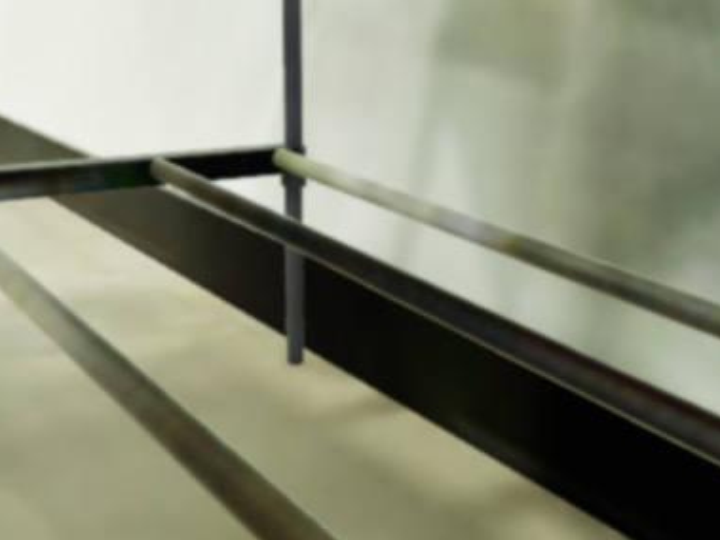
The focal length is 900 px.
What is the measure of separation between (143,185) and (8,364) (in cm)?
20.7

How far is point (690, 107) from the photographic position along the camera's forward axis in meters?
0.474

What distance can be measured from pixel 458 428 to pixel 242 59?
394 millimetres

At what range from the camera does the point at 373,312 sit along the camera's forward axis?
0.687m

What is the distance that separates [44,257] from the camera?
96.5 centimetres

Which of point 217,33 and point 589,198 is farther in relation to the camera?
point 217,33

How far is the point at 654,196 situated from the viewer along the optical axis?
0.498m

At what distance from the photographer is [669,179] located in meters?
0.489

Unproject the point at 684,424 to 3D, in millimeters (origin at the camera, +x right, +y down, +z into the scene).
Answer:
(98, 47, 278)

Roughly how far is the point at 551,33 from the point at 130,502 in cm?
37.0

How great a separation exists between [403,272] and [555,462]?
0.231 metres

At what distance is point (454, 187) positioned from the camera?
0.617 metres

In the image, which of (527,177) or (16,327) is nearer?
(527,177)

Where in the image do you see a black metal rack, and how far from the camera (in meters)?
[711, 432], 0.272 meters

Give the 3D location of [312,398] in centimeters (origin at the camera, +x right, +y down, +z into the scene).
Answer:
(-3.6, 9.6, 67.3)

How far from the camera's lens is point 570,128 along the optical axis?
1.757 ft

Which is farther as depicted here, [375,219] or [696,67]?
[375,219]

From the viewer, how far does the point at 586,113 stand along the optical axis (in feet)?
1.725
